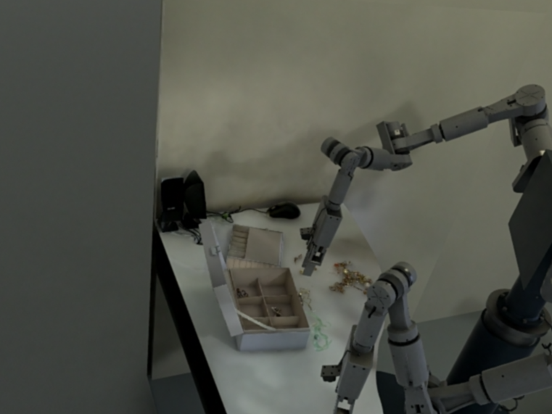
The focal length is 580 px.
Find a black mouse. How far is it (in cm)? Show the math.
Pixel: (291, 212)
Edge pixels: (266, 210), (300, 210)
Size in the image = 300 - 266 = 34 px
True size ≈ 10.7 cm
Distance from the camera = focal length * true size / size in the image = 580 * 10.7 / 34 = 182.5 cm
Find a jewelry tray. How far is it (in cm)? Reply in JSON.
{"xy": [240, 262], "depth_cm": 159.6}
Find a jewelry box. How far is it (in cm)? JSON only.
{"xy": [261, 286], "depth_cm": 155.4}
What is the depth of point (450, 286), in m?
2.570
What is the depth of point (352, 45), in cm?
160.3
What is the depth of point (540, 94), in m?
1.475
